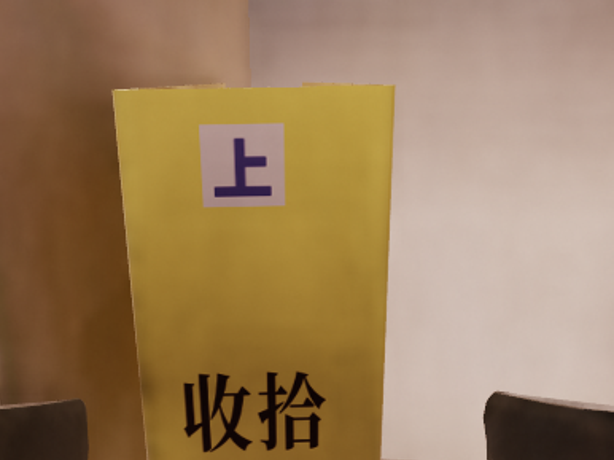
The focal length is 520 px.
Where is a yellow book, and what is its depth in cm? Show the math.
Location: (237, 226)
Endpoints: (137, 354), (384, 354)
Span in the image = 384 - 137 = 247 px
Real span ≈ 3.6 cm
Distance from the camera = focal length · real span / span in the image = 520 · 3.6 / 247 = 7.6 cm
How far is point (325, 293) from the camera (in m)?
0.074
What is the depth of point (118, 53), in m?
0.125
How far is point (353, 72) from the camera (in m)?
0.321
